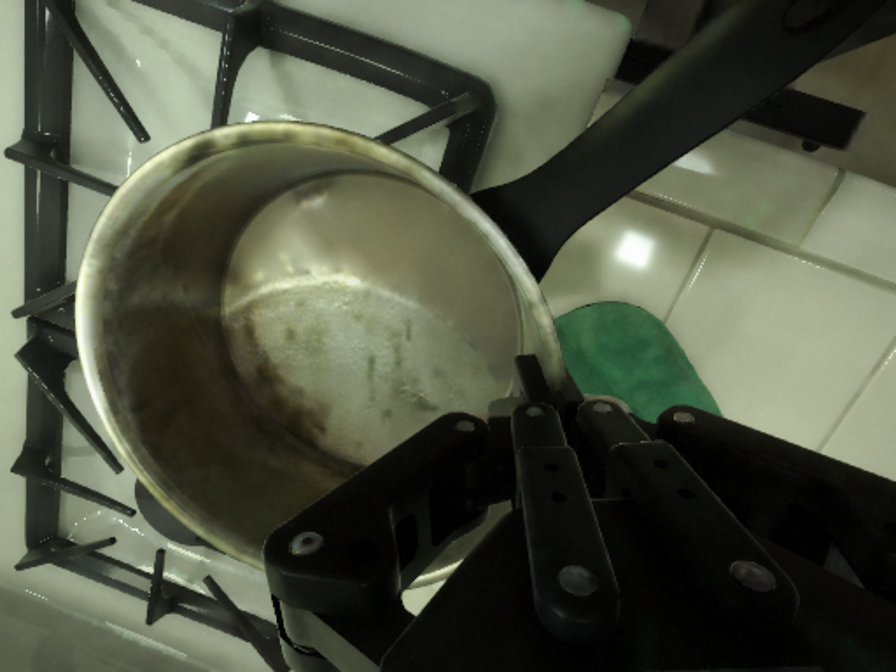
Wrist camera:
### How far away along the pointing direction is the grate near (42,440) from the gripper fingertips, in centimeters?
roughly 17.4 cm

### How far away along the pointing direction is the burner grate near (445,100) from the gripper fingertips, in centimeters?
roughly 12.3 cm

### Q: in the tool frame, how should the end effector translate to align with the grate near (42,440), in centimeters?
left by 33.5 cm, down by 13.3 cm

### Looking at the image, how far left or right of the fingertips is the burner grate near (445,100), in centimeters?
left by 3.0 cm

